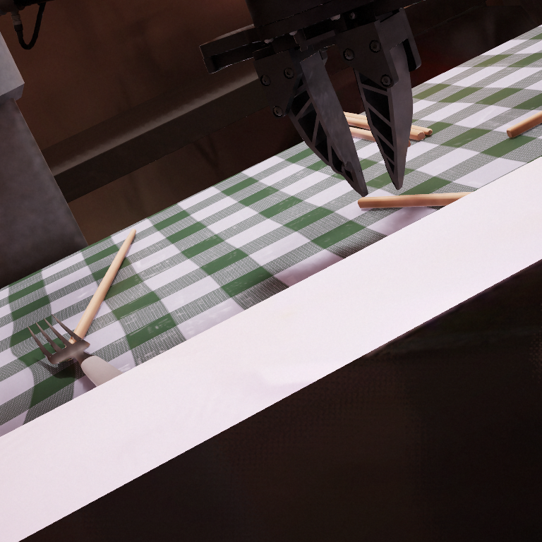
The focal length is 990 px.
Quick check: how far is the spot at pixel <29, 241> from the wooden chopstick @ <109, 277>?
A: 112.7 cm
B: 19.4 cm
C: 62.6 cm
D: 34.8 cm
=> B
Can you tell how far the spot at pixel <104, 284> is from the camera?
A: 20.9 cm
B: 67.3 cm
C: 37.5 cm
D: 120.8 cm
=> B
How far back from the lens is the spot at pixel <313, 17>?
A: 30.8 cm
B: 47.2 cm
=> B
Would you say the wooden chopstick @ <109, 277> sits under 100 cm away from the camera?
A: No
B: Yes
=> B
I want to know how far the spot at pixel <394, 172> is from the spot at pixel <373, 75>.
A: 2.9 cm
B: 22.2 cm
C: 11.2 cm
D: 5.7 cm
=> D
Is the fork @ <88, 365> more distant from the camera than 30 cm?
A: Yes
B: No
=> A
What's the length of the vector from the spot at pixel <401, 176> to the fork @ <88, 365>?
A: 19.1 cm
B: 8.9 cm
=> A
